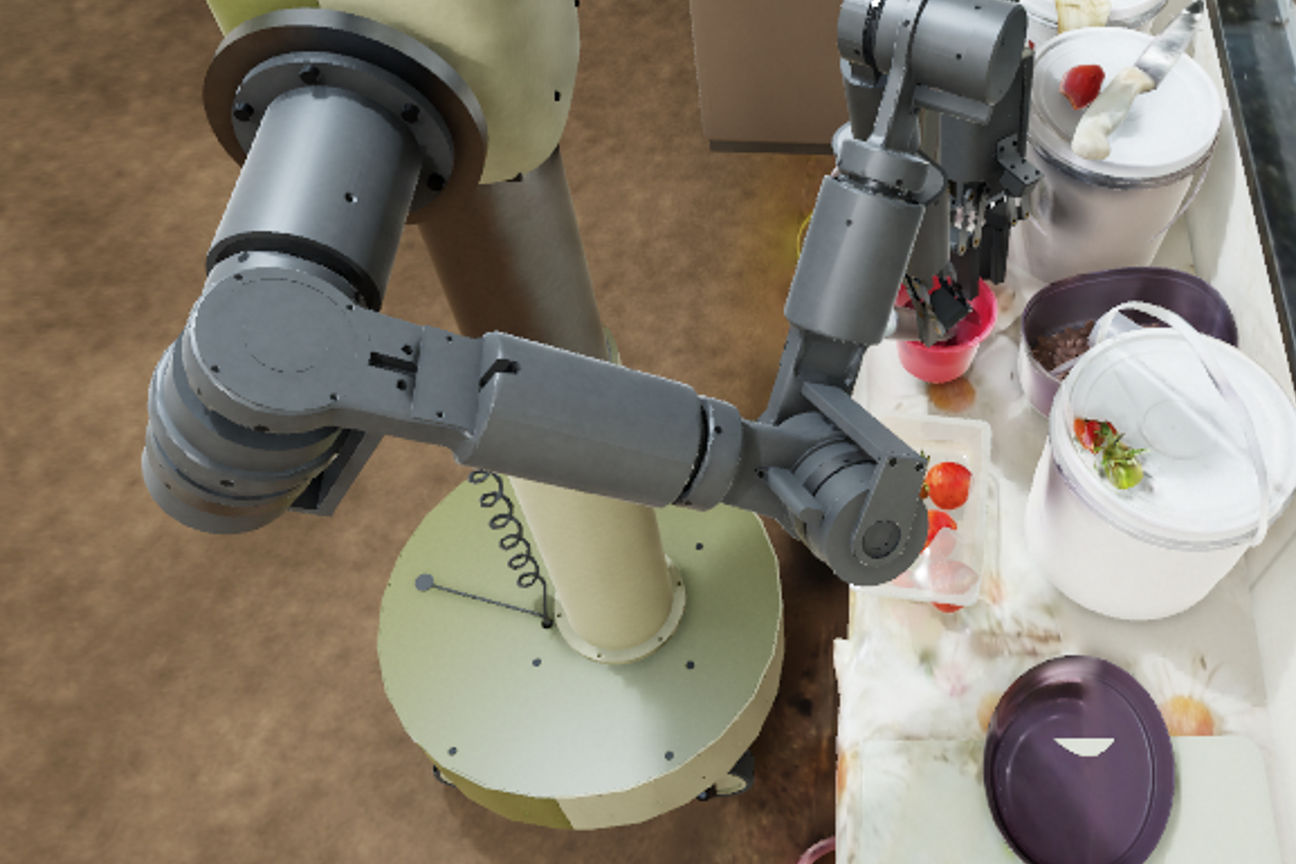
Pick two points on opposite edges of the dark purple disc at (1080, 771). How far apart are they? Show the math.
Physical size ≈ 14.3 cm
Endpoints: (984, 771), (1174, 771)
Size in the image = 1174 - 984 = 190 px
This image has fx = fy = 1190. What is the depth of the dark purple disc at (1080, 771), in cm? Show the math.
Depth = focal length · physical size / size in the image = 1190 · 14.3 / 190 = 89.6 cm
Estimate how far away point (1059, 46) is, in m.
1.139
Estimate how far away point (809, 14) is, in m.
2.428
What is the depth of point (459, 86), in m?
0.713
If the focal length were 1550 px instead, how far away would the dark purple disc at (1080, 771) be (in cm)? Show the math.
Depth = focal length · physical size / size in the image = 1550 · 14.3 / 190 = 116.7 cm
